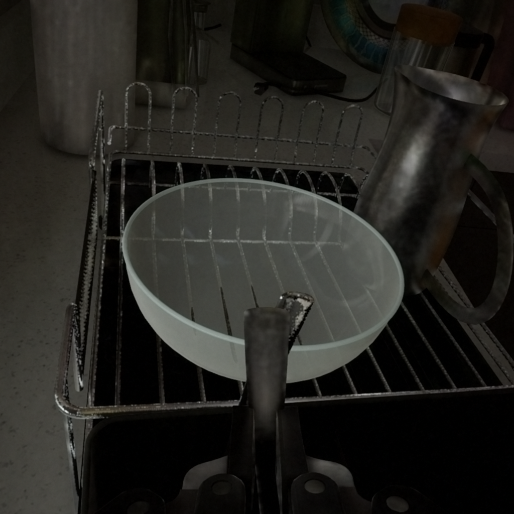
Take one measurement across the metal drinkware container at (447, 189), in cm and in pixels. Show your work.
Actual size ≈ 17.0 cm
Edges: (418, 293), (478, 81)
Size in pixels = sqrt((478 - 418)^2 + (293 - 81)^2) = 220 px
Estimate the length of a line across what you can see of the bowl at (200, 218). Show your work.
Actual size ≈ 17.9 cm
Edges: (128, 275), (404, 285)
Size in pixels = sqrt((404 - 128)^2 + (285 - 275)^2) = 276 px
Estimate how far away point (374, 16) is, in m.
1.271
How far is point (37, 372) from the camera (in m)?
0.414
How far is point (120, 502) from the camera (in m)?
0.118
